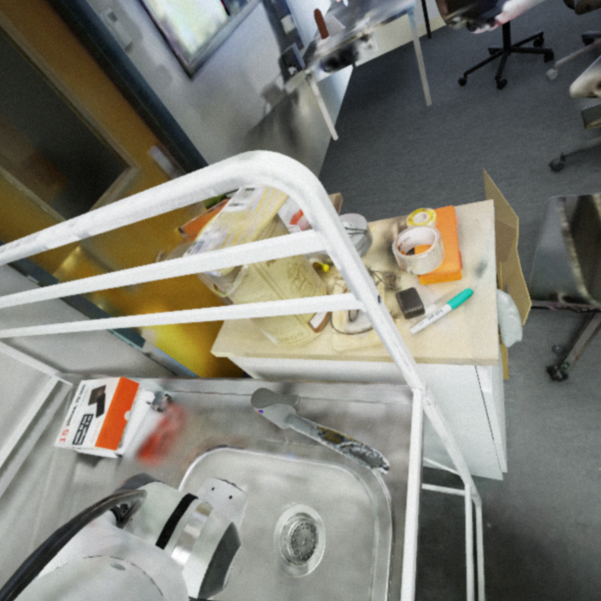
d_depth(the white box near (x=135, y=415), the sink strainer near (x=304, y=543)) (cm) = 17
distance from camera to the point at (x=392, y=465) (cm) = 53
range to the orange case near (x=450, y=259) (cm) = 68
measured depth of the point at (x=275, y=453) (cm) = 64
Distance (the point at (x=275, y=453), the point at (x=25, y=474)) (cm) = 80
the point at (x=25, y=474) depth from viewpoint (cm) = 95
lens-to-point at (x=457, y=246) distance (cm) = 69
